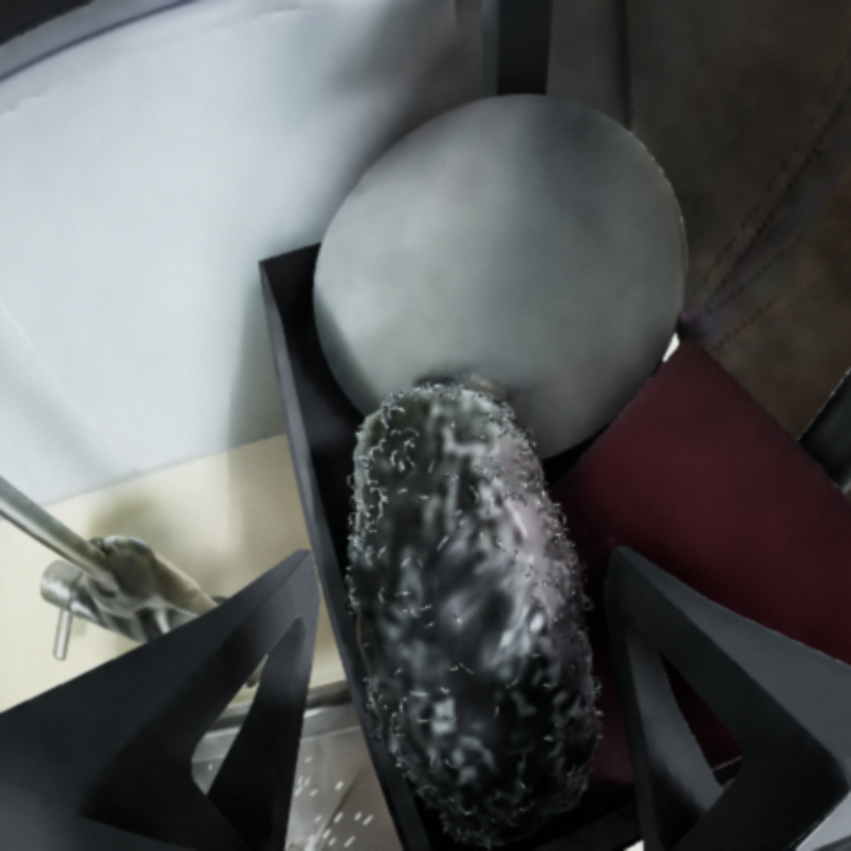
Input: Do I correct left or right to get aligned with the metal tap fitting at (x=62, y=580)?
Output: Left
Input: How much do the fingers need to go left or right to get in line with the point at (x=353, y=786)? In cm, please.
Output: 8.1 cm to the left
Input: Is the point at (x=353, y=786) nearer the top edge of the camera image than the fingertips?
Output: No
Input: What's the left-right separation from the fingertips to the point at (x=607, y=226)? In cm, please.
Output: 3.8 cm to the right
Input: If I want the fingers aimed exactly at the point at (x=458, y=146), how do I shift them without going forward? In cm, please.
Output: 0.1 cm to the left, 8.8 cm up
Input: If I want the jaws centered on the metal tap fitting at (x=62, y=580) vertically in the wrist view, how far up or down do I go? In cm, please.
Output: 4.5 cm down
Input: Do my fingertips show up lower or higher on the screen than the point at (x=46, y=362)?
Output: Lower
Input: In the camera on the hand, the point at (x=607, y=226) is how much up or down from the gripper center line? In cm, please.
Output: 6.7 cm up
